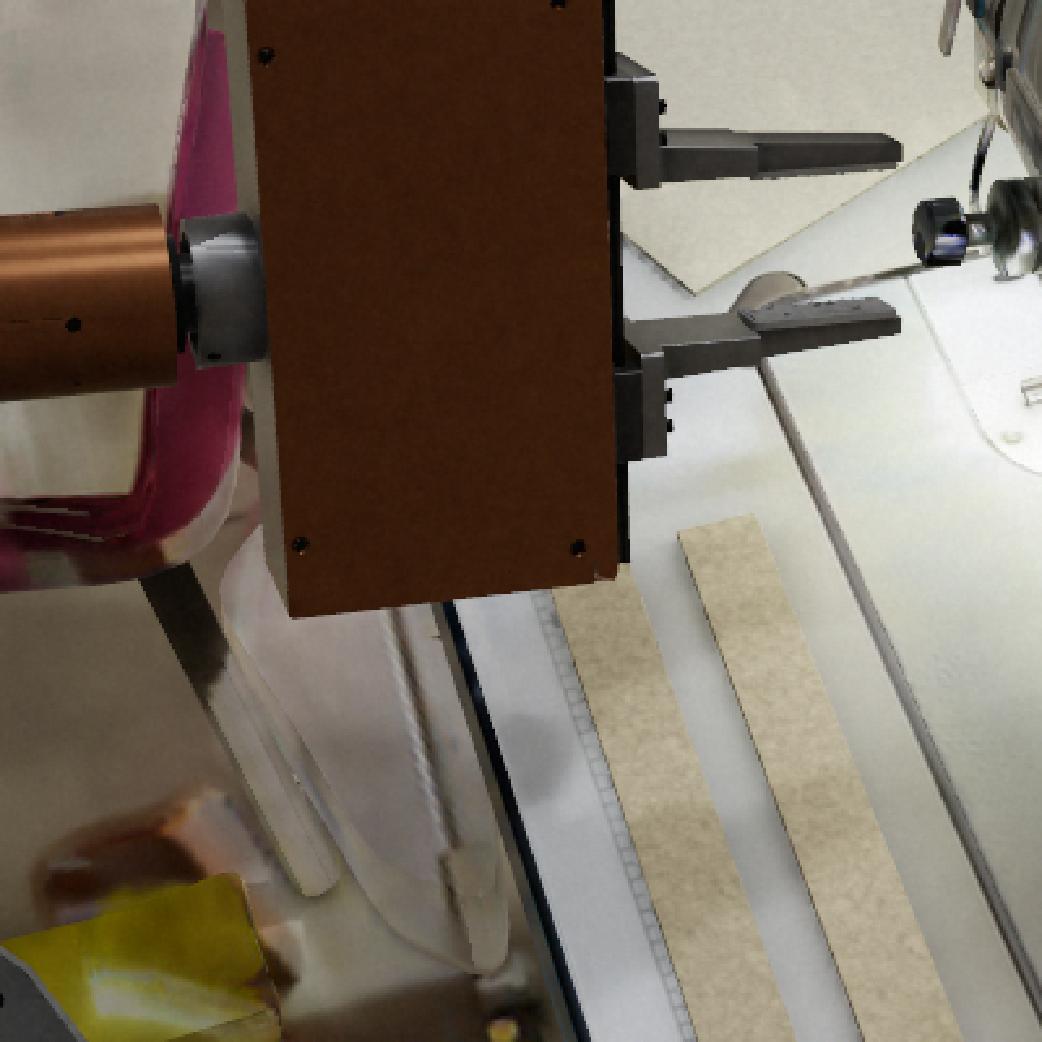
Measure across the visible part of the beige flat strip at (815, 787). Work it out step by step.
True span ≈ 2.4 cm
Edges: (776, 803), (856, 771)
Span in the image = √((856 − 776)² + (803 − 771)²) = 86 px
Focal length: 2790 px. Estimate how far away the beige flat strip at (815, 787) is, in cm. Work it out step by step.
Distance from the camera = focal length × true span ÷ span in the image = 2790 × 2.4 ÷ 86 = 77.9 cm
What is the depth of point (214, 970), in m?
1.50
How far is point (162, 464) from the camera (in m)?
1.27
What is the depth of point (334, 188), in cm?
64.6
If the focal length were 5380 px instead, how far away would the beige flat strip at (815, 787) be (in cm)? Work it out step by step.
Distance from the camera = focal length × true span ÷ span in the image = 5380 × 2.4 ÷ 86 = 150.1 cm
